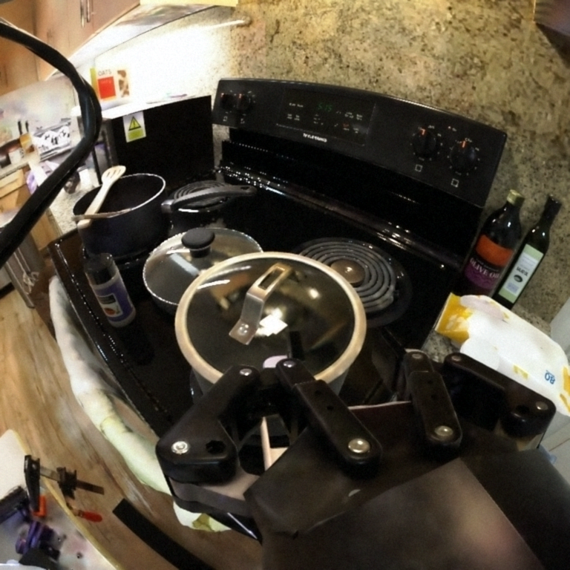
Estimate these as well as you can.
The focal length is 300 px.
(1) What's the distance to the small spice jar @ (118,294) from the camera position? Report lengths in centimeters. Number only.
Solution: 37.0
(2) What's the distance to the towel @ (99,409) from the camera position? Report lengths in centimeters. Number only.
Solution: 35.2
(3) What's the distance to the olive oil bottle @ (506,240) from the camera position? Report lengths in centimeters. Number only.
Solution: 41.1
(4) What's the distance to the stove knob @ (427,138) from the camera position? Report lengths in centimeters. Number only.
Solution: 43.3
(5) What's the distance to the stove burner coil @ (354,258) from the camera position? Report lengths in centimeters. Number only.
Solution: 52.8
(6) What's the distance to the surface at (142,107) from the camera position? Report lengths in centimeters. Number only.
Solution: 67.2
